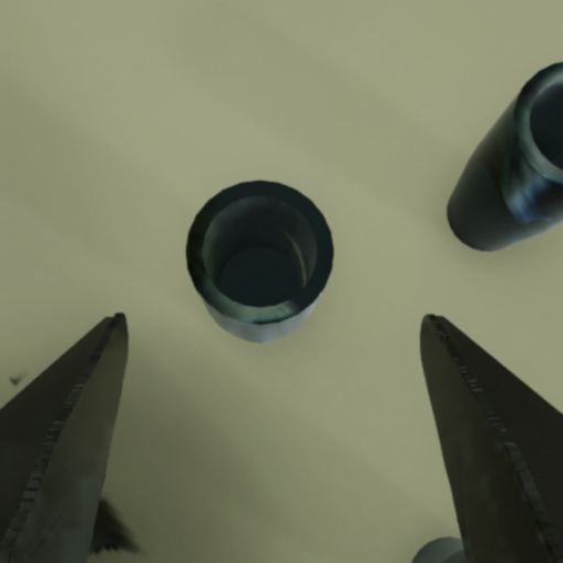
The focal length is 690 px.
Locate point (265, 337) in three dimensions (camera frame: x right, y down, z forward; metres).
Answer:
(-0.003, 0.010, 0.129)

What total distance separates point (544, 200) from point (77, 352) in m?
0.083

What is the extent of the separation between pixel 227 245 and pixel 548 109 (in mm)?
66

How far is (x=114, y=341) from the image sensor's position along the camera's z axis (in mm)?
90

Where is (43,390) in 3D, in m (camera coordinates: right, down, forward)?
(-0.026, 0.012, 0.074)

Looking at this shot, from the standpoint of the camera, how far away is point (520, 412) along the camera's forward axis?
0.071 m

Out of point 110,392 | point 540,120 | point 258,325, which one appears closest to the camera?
point 110,392

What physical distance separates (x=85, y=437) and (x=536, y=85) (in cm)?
9.2

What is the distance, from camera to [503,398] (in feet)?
0.243

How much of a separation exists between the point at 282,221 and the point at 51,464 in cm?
6.9

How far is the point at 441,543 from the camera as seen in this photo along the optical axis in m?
0.145

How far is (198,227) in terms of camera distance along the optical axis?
0.111m

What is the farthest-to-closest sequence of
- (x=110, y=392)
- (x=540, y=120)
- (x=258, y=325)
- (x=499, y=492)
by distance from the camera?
1. (x=540, y=120)
2. (x=258, y=325)
3. (x=110, y=392)
4. (x=499, y=492)

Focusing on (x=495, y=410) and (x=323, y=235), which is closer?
(x=495, y=410)

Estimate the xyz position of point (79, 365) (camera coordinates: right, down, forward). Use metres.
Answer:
(-0.024, 0.010, 0.080)

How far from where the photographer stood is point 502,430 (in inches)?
2.66

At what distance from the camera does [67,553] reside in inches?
2.70

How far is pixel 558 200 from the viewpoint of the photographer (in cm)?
12.0

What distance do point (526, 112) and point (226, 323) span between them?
0.203 feet

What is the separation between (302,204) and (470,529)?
0.185 ft

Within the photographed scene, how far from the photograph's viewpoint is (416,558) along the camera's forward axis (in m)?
0.150

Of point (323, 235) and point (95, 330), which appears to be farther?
point (323, 235)

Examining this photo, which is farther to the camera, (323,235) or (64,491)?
(323,235)
